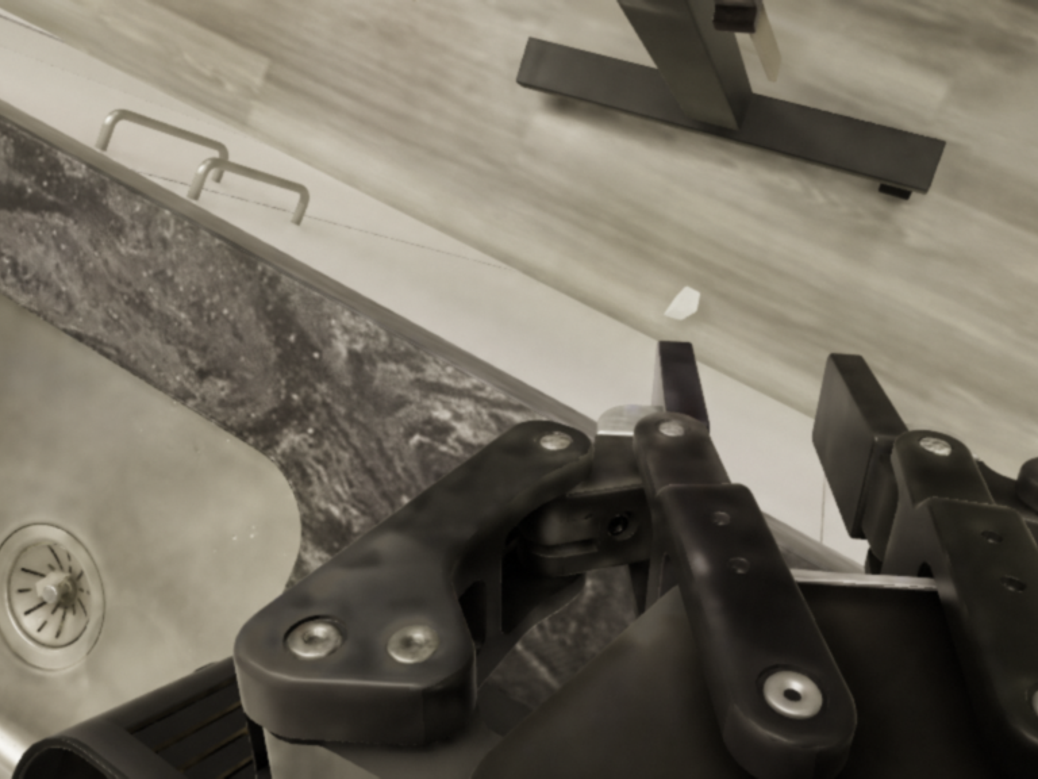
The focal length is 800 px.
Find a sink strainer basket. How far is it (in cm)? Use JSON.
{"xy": [34, 614], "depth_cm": 63.7}
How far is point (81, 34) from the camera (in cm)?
148.9
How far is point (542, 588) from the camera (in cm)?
12.3
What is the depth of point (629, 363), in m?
0.733
